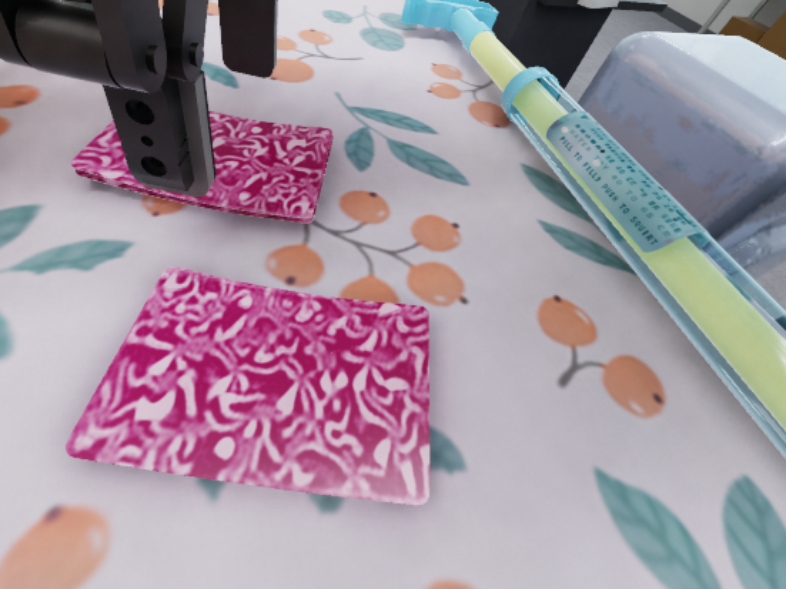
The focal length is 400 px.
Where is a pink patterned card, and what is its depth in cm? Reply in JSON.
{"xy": [206, 384], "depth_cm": 10.9}
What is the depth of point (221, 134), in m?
0.174
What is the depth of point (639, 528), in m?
0.110
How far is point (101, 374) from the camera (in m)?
0.109
